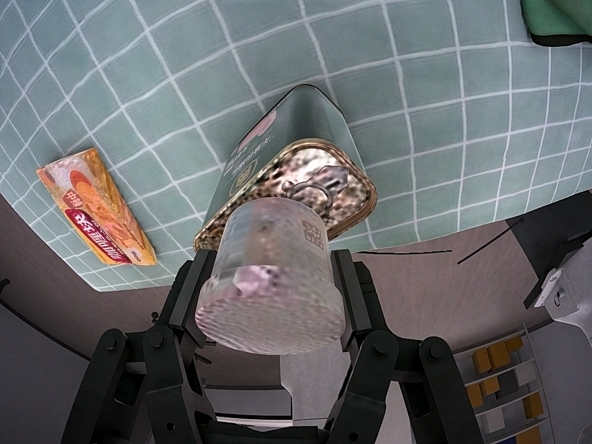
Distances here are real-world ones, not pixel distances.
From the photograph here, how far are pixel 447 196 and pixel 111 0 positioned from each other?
0.32 metres

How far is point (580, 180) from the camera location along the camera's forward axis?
0.20 m

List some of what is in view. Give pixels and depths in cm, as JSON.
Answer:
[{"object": "dark green tin", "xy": [325, 129], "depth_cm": 11.2}]

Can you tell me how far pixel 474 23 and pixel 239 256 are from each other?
204 millimetres

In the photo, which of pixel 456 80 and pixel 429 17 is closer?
pixel 429 17

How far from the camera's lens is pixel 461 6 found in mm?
113

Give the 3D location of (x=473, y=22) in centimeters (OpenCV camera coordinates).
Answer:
(11.9, -13.4, 11.9)

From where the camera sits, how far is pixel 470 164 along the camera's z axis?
19.9 centimetres

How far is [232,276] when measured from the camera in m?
0.08

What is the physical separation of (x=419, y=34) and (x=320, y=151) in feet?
0.39

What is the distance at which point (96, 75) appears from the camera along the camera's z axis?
14.1cm

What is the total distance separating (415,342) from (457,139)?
0.558 feet

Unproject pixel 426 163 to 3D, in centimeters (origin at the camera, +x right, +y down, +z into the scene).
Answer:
(10.6, -4.7, 20.0)

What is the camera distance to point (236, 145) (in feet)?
0.62

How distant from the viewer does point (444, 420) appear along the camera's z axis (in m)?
0.06

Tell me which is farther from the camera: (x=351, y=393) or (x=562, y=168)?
(x=562, y=168)

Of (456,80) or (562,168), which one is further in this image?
(562,168)

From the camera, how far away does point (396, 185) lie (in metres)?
0.22
